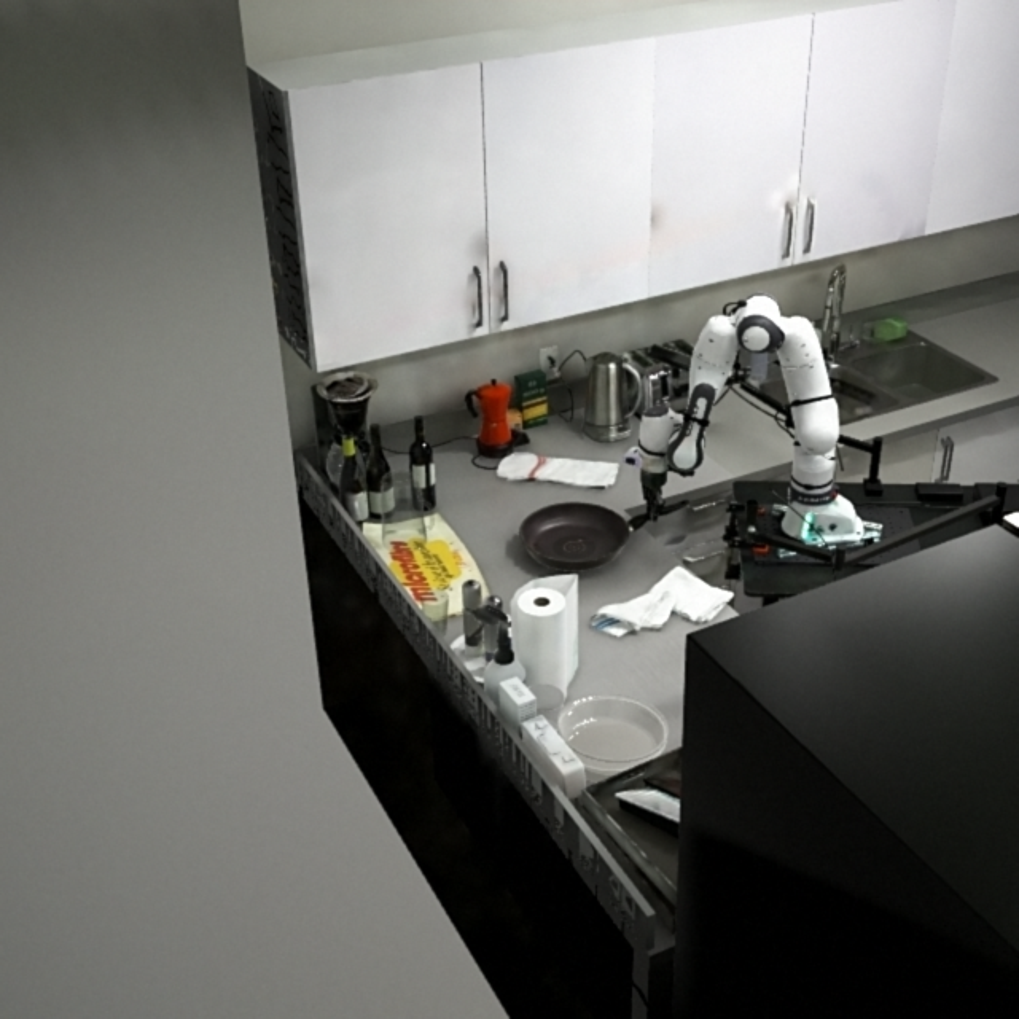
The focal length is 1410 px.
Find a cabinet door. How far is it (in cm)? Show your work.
Pixel: (403, 249)
Opposite edges: (382, 74), (411, 351)
Apparent span = √((411 - 382)² + (351 - 74)²) = 279 px
Real span ≈ 77.5 cm
Depth = focal length · real span / apparent span = 1410 · 77.5 / 279 = 391.7 cm
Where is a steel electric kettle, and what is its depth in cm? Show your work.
Pixel: (604, 366)
Opposite edges: (609, 442), (614, 353)
Apparent span = √((614 - 609)² + (442 - 353)²) = 89 px
Real span ≈ 28.7 cm
Depth = focal length · real span / apparent span = 1410 · 28.7 / 89 = 454.7 cm
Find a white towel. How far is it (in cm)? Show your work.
Pixel: (570, 475)
Opposite edges: (499, 464), (616, 476)
Apparent span = √((616 - 499)² + (476 - 464)²) = 118 px
Real span ≈ 36.9 cm
Depth = focal length · real span / apparent span = 1410 · 36.9 / 118 = 440.9 cm
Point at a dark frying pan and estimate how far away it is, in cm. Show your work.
Pixel: (591, 540)
Opposite edges: (519, 536), (628, 536)
Apparent span = 628 - 519 = 109 px
Real span ≈ 31.3 cm
Depth = focal length · real span / apparent span = 1410 · 31.3 / 109 = 404.9 cm
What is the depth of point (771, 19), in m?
4.043
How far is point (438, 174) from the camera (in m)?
3.798
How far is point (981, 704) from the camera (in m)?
2.093
